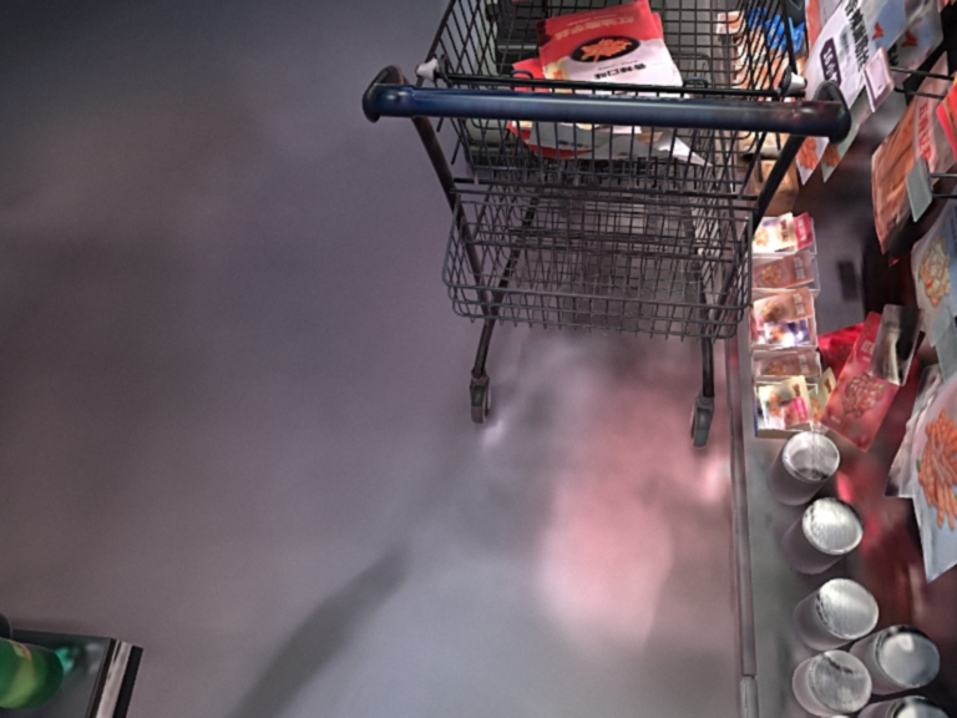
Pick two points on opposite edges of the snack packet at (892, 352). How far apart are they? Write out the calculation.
True span ≈ 11.1 cm
Opposite edges: (885, 380), (905, 306)
Span in the image = √((905 − 885)² + (380 − 306)²) = 77 px
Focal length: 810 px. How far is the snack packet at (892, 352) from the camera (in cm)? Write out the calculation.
Distance = focal length × true span / span in the image = 810 × 11.1 / 77 = 116.8 cm
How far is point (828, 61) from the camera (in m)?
1.43
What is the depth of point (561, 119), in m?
0.80
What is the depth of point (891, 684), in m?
1.20
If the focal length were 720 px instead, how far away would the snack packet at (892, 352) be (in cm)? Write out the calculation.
Distance = focal length × true span / span in the image = 720 × 11.1 / 77 = 103.8 cm
